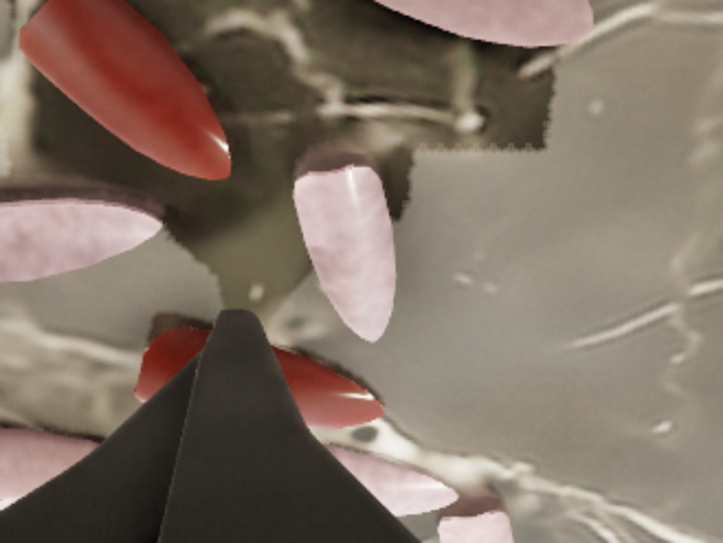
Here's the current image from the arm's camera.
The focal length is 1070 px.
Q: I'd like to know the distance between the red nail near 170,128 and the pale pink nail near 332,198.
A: ~1.6 centimetres
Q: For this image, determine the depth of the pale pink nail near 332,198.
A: ~9.8 centimetres
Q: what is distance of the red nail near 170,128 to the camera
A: ~9.4 centimetres
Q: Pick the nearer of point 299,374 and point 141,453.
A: Point 141,453
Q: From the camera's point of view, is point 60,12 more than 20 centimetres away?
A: No
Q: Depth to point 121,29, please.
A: ~9.0 centimetres
